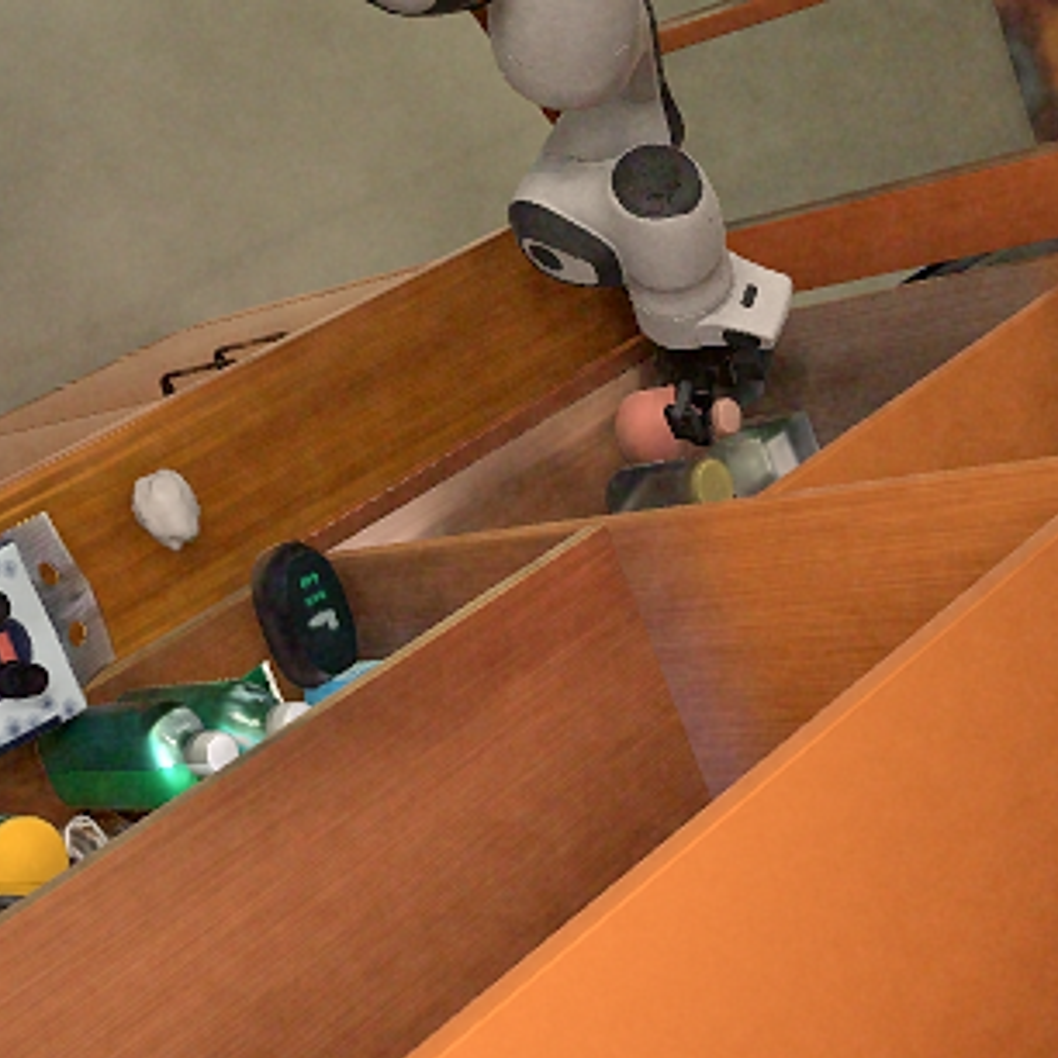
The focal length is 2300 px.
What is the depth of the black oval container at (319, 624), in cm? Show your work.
Real size ≈ 11.9 cm
Edge pixels: (280, 542), (327, 683)
Size in the image = √((327 − 280)² + (683 − 542)²) = 149 px
Depth = focal length × real size ÷ size in the image = 2300 × 11.9 ÷ 149 = 183.7 cm
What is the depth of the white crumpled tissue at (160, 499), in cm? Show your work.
Real size ≈ 6.0 cm
Edge pixels: (142, 477), (193, 538)
Size in the image = √((193 − 142)² + (538 − 477)²) = 80 px
Depth = focal length × real size ÷ size in the image = 2300 × 6.0 ÷ 80 = 172.5 cm
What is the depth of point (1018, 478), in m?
1.397
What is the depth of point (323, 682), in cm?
185.1
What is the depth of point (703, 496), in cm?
205.8
